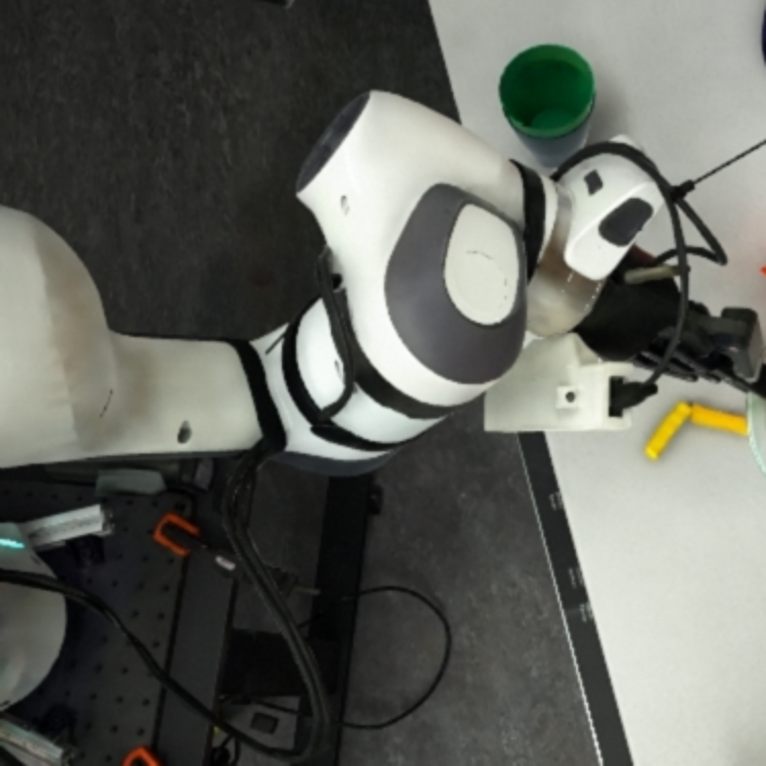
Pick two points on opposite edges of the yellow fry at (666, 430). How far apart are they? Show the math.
True size ≈ 5.3 cm
Edge pixels: (647, 456), (686, 404)
Apparent size = sqrt((686 - 647)^2 + (456 - 404)^2) = 65 px
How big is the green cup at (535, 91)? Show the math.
True size ≈ 8.1 cm
Edge pixels: (498, 91), (594, 91)
Apparent size = 594 - 498 = 96 px
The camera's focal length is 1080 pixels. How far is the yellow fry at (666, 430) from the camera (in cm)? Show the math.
Depth = focal length * true size / apparent size = 1080 * 5.3 / 65 = 88.1 cm
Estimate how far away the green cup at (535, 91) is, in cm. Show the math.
Depth = focal length * true size / apparent size = 1080 * 8.1 / 96 = 91.1 cm
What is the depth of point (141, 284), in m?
1.977
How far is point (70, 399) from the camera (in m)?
0.416
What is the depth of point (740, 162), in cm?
95.5
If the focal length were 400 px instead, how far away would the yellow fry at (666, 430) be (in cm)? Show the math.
Depth = focal length * true size / apparent size = 400 * 5.3 / 65 = 32.6 cm
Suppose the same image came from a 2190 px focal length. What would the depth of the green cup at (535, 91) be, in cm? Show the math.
Depth = focal length * true size / apparent size = 2190 * 8.1 / 96 = 184.8 cm
